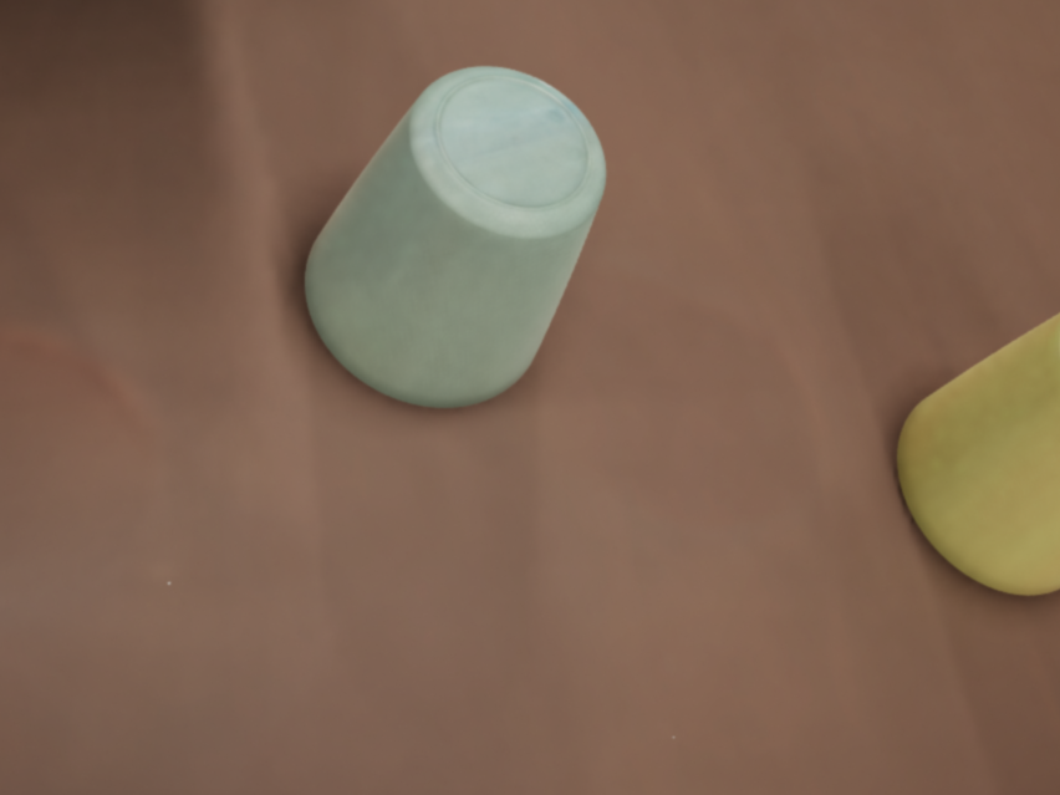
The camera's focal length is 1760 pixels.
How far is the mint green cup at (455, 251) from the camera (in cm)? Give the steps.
True span ≈ 10.4 cm
Edge pixels: (367, 385), (562, 93)
Span in the image = sqrt((562 - 367)^2 + (385 - 93)^2) = 351 px
Depth = focal length * true span / span in the image = 1760 * 10.4 / 351 = 52.1 cm
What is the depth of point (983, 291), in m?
0.636
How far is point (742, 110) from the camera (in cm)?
63.9
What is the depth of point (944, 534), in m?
0.563
